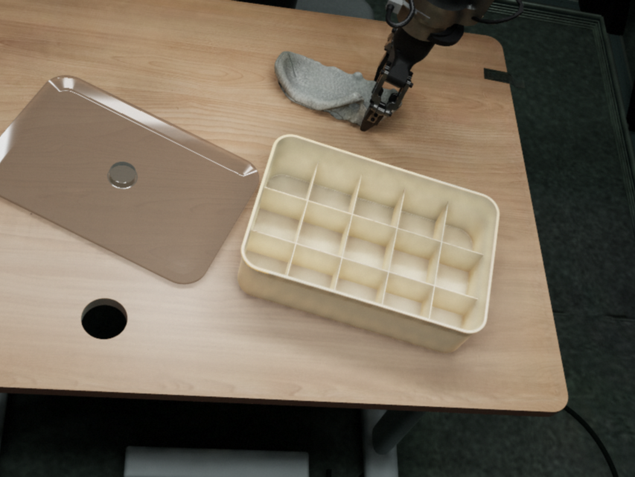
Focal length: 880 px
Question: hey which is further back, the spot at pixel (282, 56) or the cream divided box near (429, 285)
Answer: the spot at pixel (282, 56)

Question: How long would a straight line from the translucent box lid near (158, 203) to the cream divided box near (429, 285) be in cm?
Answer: 33.8 centimetres

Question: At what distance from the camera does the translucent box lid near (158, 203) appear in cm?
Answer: 106.6 centimetres

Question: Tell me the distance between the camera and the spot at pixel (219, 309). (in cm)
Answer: 101.3 centimetres

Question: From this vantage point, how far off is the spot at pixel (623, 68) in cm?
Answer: 224.6 centimetres

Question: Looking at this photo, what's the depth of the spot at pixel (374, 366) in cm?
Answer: 101.9 centimetres

